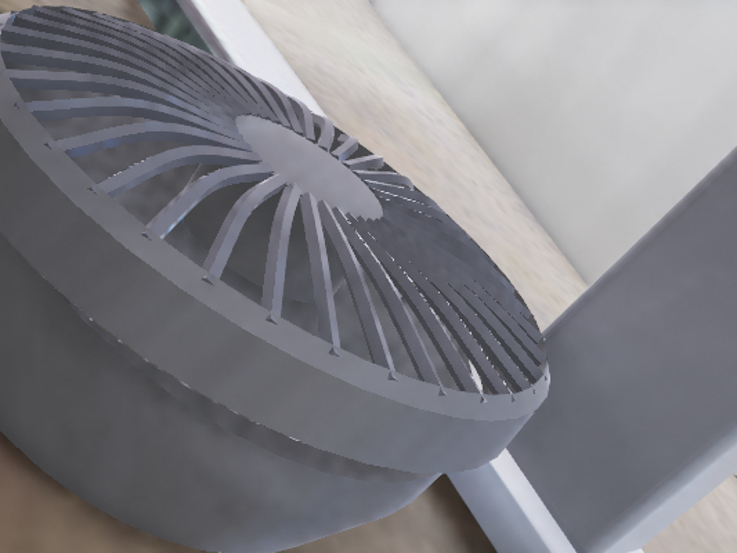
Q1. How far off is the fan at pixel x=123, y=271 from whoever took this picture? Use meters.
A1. 0.239 m.

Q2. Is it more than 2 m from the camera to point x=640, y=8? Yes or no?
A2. No.

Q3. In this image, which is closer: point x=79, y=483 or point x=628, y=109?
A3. Point x=79, y=483.

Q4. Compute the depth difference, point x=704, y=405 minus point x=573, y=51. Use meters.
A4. -0.451 m.

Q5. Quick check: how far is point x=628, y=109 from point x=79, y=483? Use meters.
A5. 0.584 m.

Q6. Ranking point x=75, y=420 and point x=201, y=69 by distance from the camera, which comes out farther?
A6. Point x=201, y=69.

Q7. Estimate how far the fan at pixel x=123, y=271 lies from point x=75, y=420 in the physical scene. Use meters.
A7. 0.050 m.

